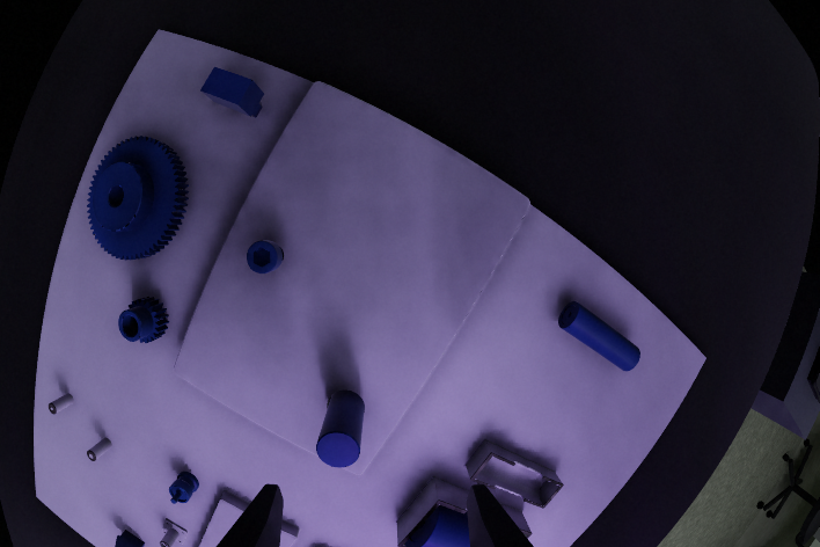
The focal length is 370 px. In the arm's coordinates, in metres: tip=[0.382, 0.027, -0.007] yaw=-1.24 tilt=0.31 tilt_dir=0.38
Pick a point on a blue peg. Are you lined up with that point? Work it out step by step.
Blue peg: at (341, 443)
Where the gripper would land: (377, 415)
Gap right in the image ≈ -0.012 m
Gap up in the image ≈ 0.007 m, after correcting for the viewing angle (in raw pixels, the point is below the landing spot)
Image right, in the arm's axes = (cos(yaw), sin(yaw)) = (cos(-1.24), sin(-1.24)) = (0.325, -0.946)
Image up, in the arm's axes = (-sin(yaw), cos(yaw)) = (0.946, 0.325)
Move = gap right * image right + gap up * image up = -0.012 * (0.325, -0.946) + 0.007 * (0.946, 0.325) = (0.003, 0.014) m
Goal = tip + move = (0.382, 0.027) + (0.003, 0.014) = (0.385, 0.041) m
Length of the move = sqrt(0.003^2 + 0.014^2) = 0.014 m
Lined up (within 0.02 m)? 0.014 < 0.02, so yes
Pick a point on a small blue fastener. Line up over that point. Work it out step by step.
Small blue fastener: at (266, 252)
Where the gripper would land: (377, 415)
Gap right in the image ≈ -0.042 m
Gap up in the image ≈ 0.074 m
Image right, in the arm's axes = (cos(yaw), sin(yaw)) = (cos(-1.24), sin(-1.24)) = (0.325, -0.946)
Image up, in the arm's axes = (-sin(yaw), cos(yaw)) = (0.946, 0.325)
Move = gap right * image right + gap up * image up = -0.042 * (0.325, -0.946) + 0.074 * (0.946, 0.325) = (0.056, 0.064) m
Goal = tip + move = (0.382, 0.027) + (0.056, 0.064) = (0.438, 0.091) m
Length of the move = sqrt(0.056^2 + 0.064^2) = 0.085 m
Lined up already (within 0.02 m)? 0.085 >= 0.02, so no
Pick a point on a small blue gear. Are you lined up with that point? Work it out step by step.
Small blue gear: at (153, 319)
Where the gripper would land: (377, 415)
Gap right in the image ≈ -0.109 m
Gap up in the image ≈ 0.044 m
Image right, in the arm's axes = (cos(yaw), sin(yaw)) = (cos(-1.24), sin(-1.24)) = (0.325, -0.946)
Image up, in the arm's axes = (-sin(yaw), cos(yaw)) = (0.946, 0.325)
Move = gap right * image right + gap up * image up = -0.109 * (0.325, -0.946) + 0.044 * (0.946, 0.325) = (0.006, 0.117) m
Goal = tip + move = (0.382, 0.027) + (0.006, 0.117) = (0.388, 0.144) m
Length of the move = sqrt(0.006^2 + 0.117^2) = 0.117 m
Lined up (within 0.02 m)? 0.117 >= 0.02, so no
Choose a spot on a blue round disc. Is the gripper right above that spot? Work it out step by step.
Blue round disc: at (144, 175)
Where the gripper would land: (377, 415)
Gap right in the image ≈ -0.107 m
Gap up in the image ≈ 0.112 m
Image right, in the arm's axes = (cos(yaw), sin(yaw)) = (cos(-1.24), sin(-1.24)) = (0.325, -0.946)
Image up, in the arm's axes = (-sin(yaw), cos(yaw)) = (0.946, 0.325)
Move = gap right * image right + gap up * image up = -0.107 * (0.325, -0.946) + 0.112 * (0.946, 0.325) = (0.071, 0.138) m
Goal = tip + move = (0.382, 0.027) + (0.071, 0.138) = (0.453, 0.165) m
Length of the move = sqrt(0.071^2 + 0.138^2) = 0.155 m
Lined up (within 0.02 m)? 0.155 >= 0.02, so no
